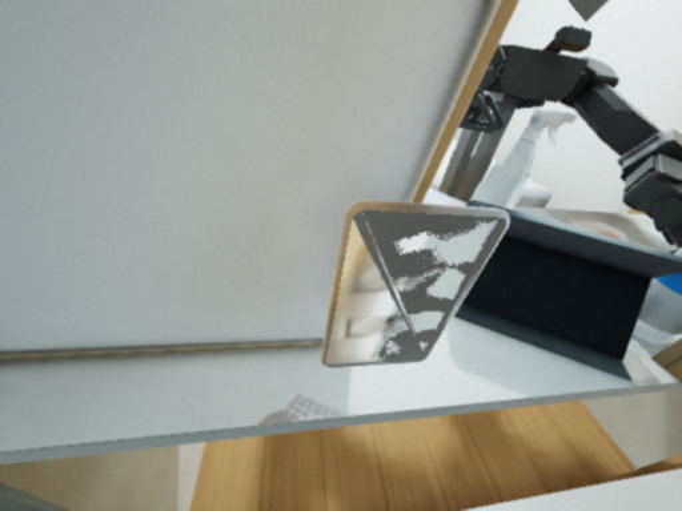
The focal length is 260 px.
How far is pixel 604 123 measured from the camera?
2.463 feet

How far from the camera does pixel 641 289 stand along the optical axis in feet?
1.13

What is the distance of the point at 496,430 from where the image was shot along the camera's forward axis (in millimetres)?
996

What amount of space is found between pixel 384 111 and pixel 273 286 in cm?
15.4

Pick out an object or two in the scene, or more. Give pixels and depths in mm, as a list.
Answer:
- white spray bottle (497,185): 575 mm
- rounded rectangular panel (401,286): 154 mm

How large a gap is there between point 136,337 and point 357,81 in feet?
0.97

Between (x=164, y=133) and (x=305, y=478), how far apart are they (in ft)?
3.36

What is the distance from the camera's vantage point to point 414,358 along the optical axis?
0.20m

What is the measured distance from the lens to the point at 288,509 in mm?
748

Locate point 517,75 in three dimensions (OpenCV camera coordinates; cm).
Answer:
(53.1, -54.3, 77.2)

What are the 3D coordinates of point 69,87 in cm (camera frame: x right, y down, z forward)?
(-10.6, -6.6, 10.1)

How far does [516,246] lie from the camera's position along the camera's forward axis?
37.9 cm

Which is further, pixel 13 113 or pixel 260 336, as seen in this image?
pixel 260 336

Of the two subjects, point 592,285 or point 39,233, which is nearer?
point 39,233

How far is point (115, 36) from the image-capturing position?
9.2cm

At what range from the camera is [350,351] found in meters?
0.19

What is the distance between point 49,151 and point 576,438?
1.59 m
